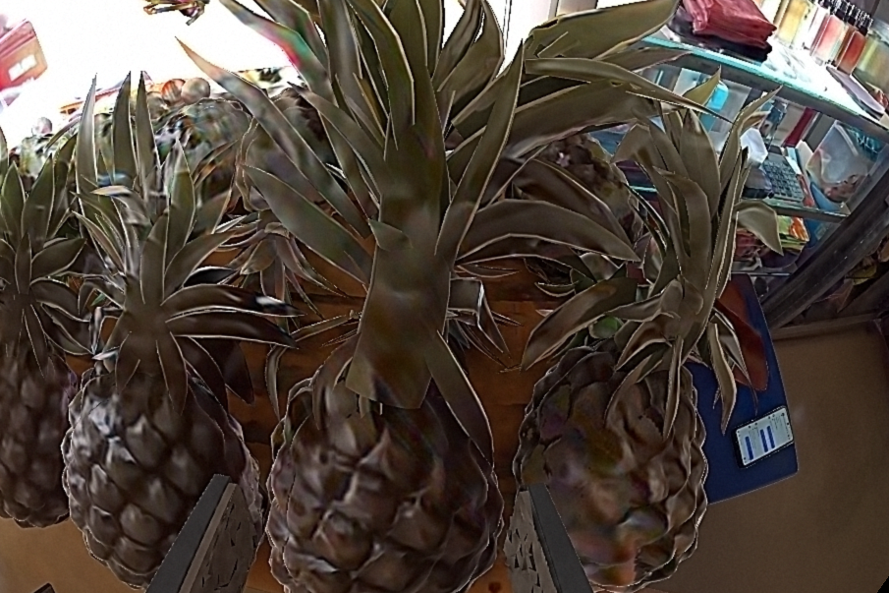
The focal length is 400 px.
Relative to the camera, the pineapple near (350, 504) sits at a depth of 108 mm.
The TCP must translate sideways to align with pixel (605, 18), by 83 mm to the right.
In the wrist camera view, aligning the jaws with pixel (467, 193) takes a move of 25 mm to the right and 70 mm up.
